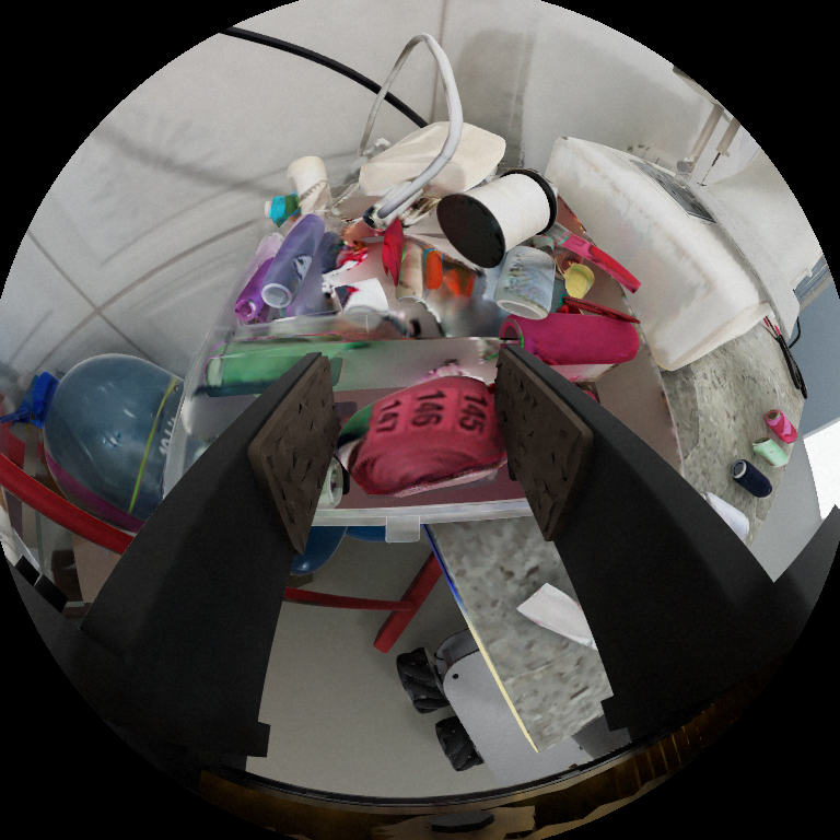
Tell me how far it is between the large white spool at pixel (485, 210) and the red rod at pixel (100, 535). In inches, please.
12.9
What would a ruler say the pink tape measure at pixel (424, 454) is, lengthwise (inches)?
1.7
